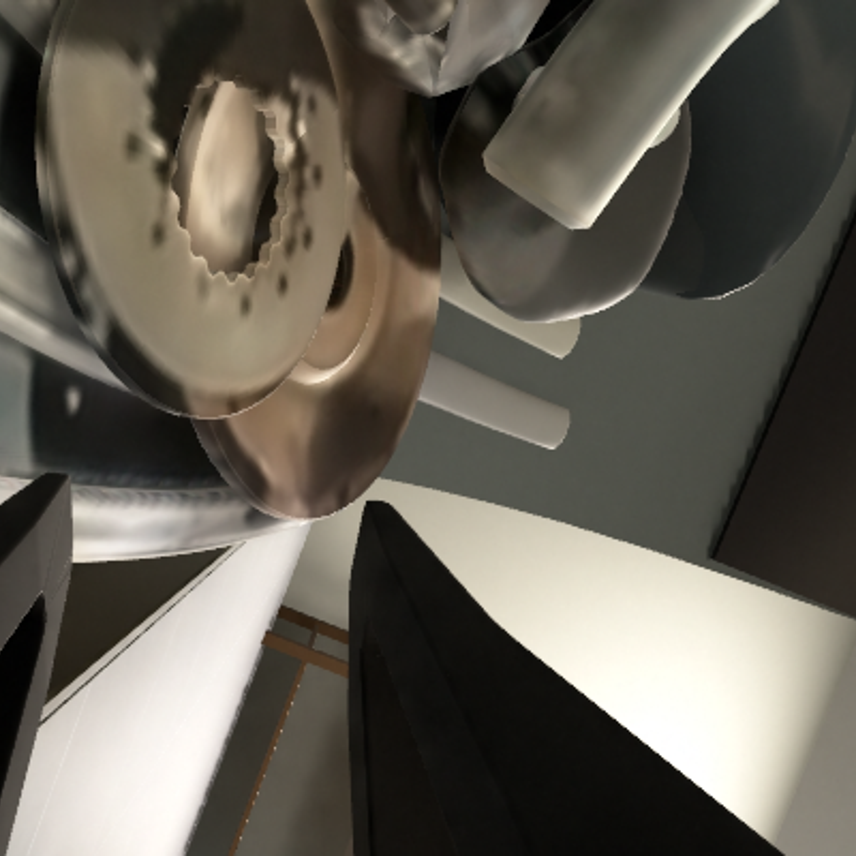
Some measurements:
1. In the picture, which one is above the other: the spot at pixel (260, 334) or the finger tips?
The spot at pixel (260, 334).
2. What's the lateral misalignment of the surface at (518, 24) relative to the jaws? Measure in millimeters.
Right: 62 millimeters.
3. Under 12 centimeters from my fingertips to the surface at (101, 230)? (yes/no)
Yes.
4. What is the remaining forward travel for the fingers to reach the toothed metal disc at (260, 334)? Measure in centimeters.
7.8 centimeters.
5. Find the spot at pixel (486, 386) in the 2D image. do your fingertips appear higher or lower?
Lower.
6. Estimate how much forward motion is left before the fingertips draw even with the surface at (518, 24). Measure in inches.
5.7 inches.
